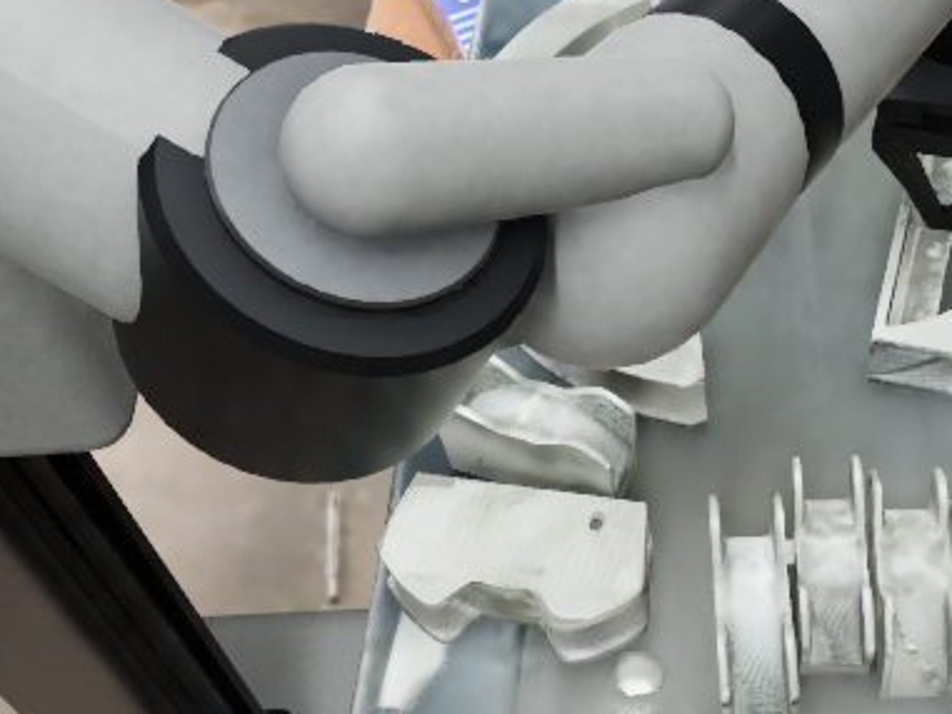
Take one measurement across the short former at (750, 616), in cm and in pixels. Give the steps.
True size ≈ 2.9 cm
Edge pixels: (717, 619), (791, 614)
Apparent size = √((791 − 717)² + (619 − 614)²) = 74 px
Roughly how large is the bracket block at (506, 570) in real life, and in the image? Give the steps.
True size ≈ 11.8 cm
Edge pixels: (377, 553), (649, 590)
Apparent size = √((649 − 377)² + (590 − 553)²) = 275 px
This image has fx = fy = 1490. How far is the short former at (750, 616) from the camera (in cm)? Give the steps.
Depth = focal length × true size / apparent size = 1490 × 2.9 / 74 = 58.4 cm
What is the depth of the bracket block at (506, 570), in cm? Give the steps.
Depth = focal length × true size / apparent size = 1490 × 11.8 / 275 = 63.9 cm
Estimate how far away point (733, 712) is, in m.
0.59
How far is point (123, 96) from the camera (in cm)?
29.9
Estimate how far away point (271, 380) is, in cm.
30.0
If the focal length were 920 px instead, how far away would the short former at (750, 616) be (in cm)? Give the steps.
Depth = focal length × true size / apparent size = 920 × 2.9 / 74 = 36.1 cm
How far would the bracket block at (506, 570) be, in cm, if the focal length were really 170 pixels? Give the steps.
Depth = focal length × true size / apparent size = 170 × 11.8 / 275 = 7.3 cm
